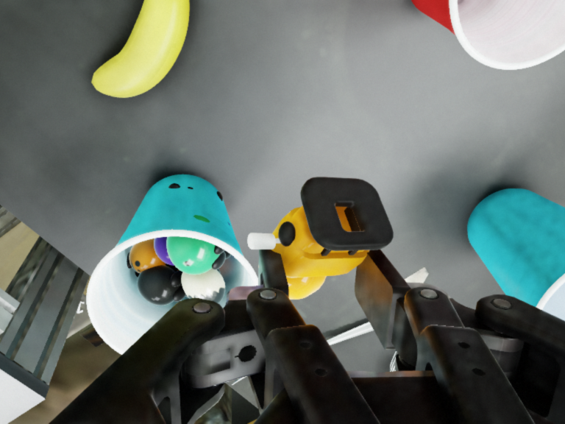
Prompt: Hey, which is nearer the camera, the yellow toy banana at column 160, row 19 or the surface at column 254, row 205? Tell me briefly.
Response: It's the yellow toy banana at column 160, row 19.

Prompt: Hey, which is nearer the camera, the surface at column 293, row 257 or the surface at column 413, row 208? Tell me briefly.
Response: It's the surface at column 293, row 257.

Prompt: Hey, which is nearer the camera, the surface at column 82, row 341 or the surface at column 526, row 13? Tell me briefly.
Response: It's the surface at column 526, row 13.

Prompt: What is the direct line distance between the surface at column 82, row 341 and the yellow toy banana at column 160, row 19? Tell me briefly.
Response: 1292 millimeters or so.

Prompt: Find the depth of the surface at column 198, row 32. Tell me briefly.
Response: It's about 285 millimeters away.

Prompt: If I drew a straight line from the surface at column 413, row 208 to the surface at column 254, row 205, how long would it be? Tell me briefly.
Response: Just about 131 millimeters.

